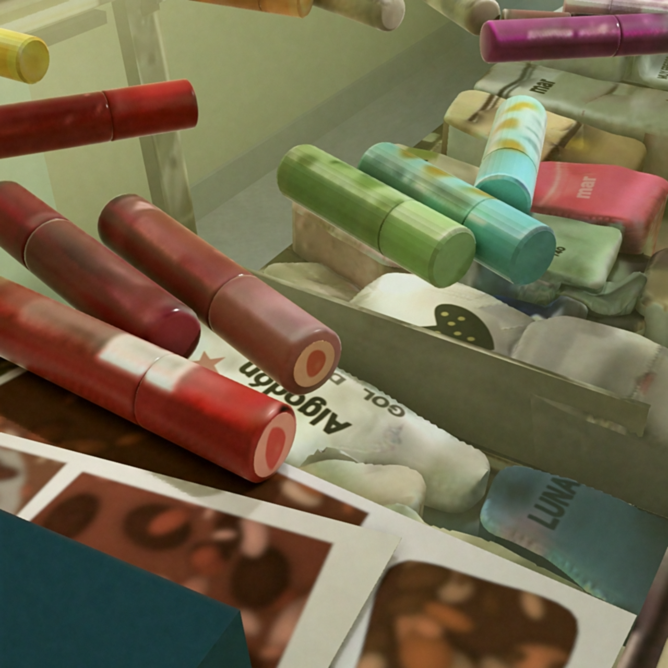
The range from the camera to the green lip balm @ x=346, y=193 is 0.285 meters.
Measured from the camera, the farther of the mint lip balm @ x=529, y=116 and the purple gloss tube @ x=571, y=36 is the purple gloss tube.
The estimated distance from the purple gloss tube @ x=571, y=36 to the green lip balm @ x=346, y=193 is 0.182 meters.
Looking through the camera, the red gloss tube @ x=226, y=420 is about 0.200 meters away.
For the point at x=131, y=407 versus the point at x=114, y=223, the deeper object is the point at x=114, y=223.
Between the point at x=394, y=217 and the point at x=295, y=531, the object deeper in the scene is the point at x=394, y=217.
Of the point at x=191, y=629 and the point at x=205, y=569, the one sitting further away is the point at x=205, y=569.
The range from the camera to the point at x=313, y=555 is 0.188 meters.
